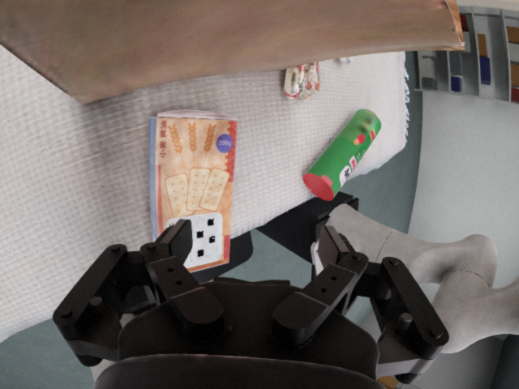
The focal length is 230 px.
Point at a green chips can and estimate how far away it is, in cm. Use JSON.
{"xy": [326, 164], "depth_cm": 38.0}
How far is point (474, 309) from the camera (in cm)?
21.6
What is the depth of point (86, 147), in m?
0.202
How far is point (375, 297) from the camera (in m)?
0.099
